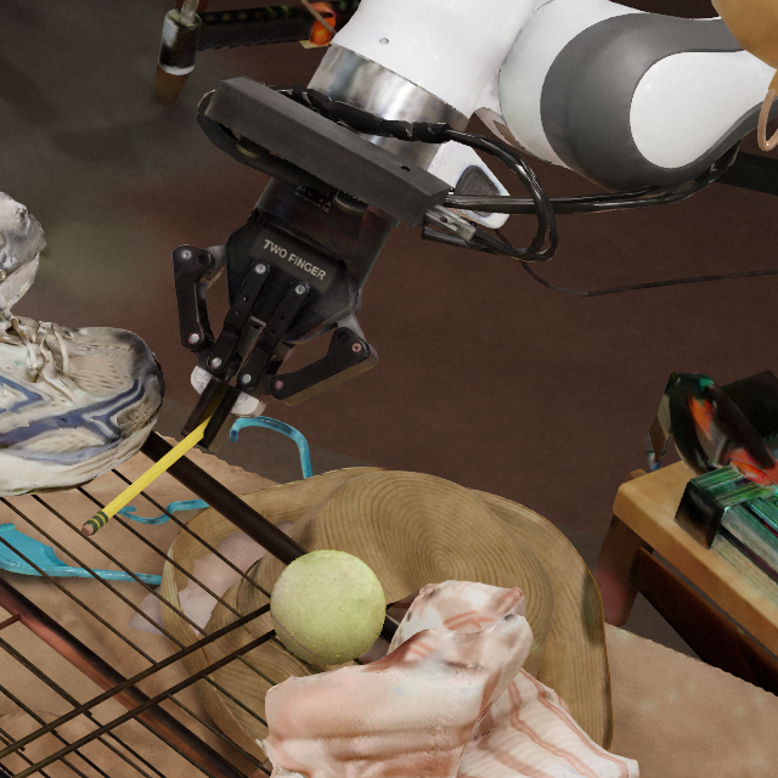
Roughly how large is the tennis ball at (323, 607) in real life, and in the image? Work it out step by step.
Real span ≈ 6.4 cm
Edge pixels: (269, 607), (385, 607)
Apparent span = 385 - 269 = 116 px
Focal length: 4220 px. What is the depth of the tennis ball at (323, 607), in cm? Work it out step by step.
Distance = focal length * real span / apparent span = 4220 * 6.4 / 116 = 232.8 cm
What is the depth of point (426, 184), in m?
2.243
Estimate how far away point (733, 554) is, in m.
3.098
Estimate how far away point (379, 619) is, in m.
2.339
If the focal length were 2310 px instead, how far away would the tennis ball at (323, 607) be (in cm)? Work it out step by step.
Distance = focal length * real span / apparent span = 2310 * 6.4 / 116 = 127.4 cm
